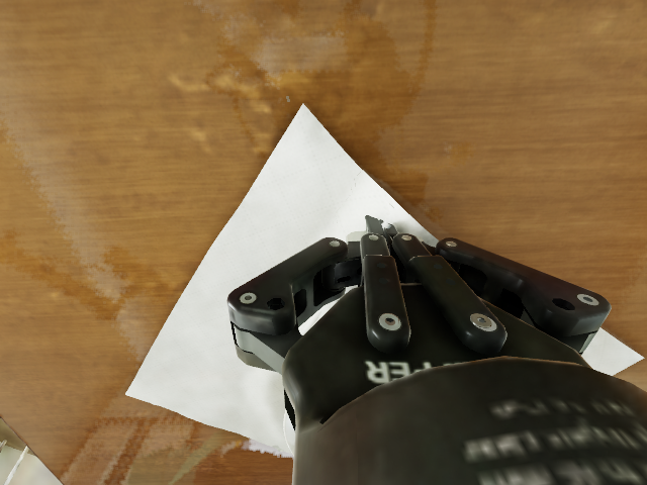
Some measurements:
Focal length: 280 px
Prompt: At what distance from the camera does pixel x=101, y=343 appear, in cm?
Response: 22.4 cm

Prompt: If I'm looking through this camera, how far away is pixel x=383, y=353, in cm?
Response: 7.5 cm

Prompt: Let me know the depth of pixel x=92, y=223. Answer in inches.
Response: 7.0 in

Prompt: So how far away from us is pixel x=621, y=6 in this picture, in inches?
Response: 5.1 in

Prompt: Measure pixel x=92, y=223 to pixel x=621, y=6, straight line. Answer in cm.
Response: 30.4 cm

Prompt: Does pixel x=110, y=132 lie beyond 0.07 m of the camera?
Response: yes

